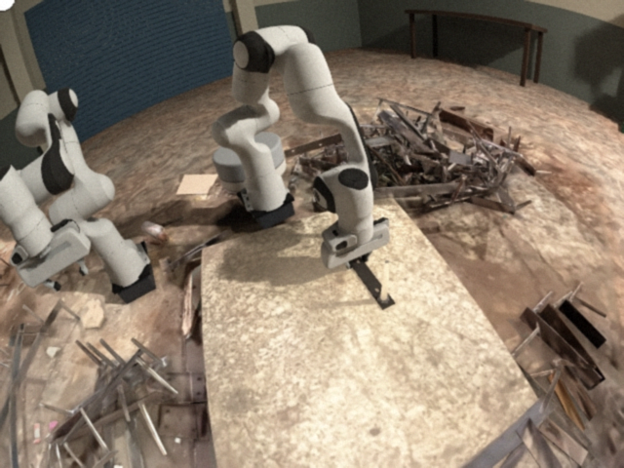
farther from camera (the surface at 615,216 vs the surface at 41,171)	The surface at 615,216.
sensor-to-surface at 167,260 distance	98.7 cm.
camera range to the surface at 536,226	87.2 cm.
